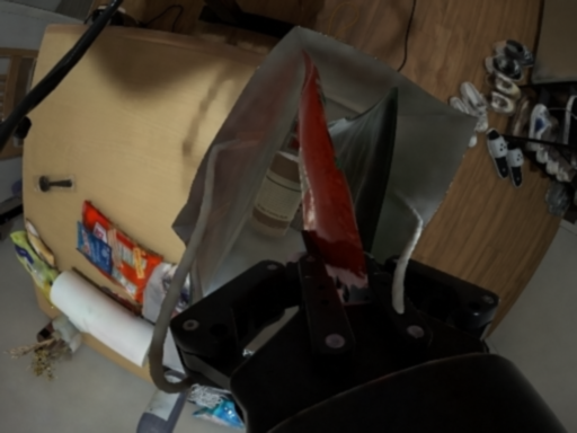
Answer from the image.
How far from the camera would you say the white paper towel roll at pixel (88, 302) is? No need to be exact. 0.46m or so.
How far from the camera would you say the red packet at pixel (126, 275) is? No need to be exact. 0.46m or so.
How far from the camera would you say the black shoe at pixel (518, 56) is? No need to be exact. 0.78m or so.
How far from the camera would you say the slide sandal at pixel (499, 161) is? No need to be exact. 1.03m or so.
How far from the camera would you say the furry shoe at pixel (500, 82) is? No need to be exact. 0.91m or so.
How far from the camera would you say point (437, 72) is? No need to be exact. 0.97m or so.
